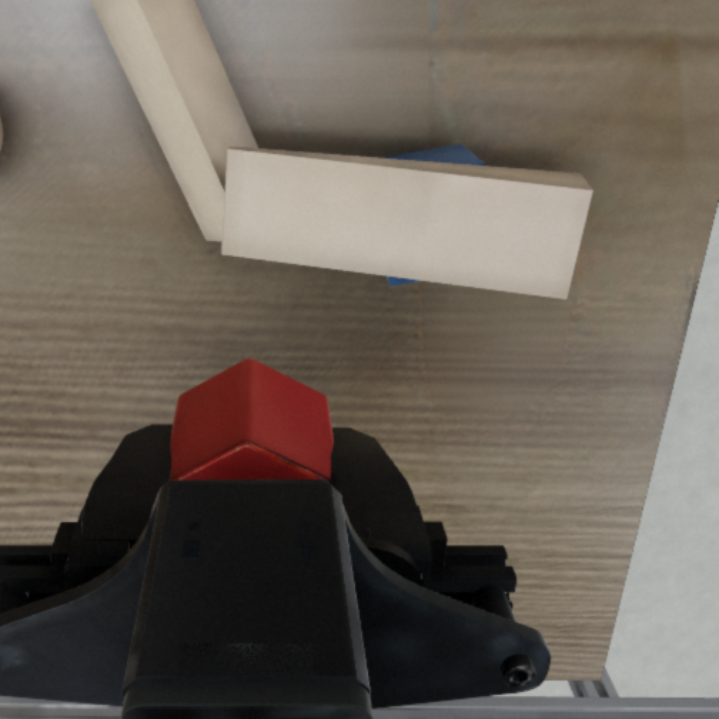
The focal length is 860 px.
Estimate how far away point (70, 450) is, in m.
0.295
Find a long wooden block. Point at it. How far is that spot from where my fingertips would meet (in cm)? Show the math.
Where the fingertips would meet: pixel (251, 466), depth ~ 20.6 cm
Long wooden block: pixel (377, 214), depth ~ 22.1 cm
Ahead = object depth - fingertip depth = 22.1 - 20.6 = 1.5 cm
Right of the fingertips ~ 3.2 cm
Down from the fingertips ~ -6.3 cm
Distance = sqrt(ahead**2 + right**2 + down**2) = sqrt(1.5**2 + 3.2**2 + (-6.3)**2) = 7.2 cm
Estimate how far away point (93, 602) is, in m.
0.141
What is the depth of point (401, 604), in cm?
14.1
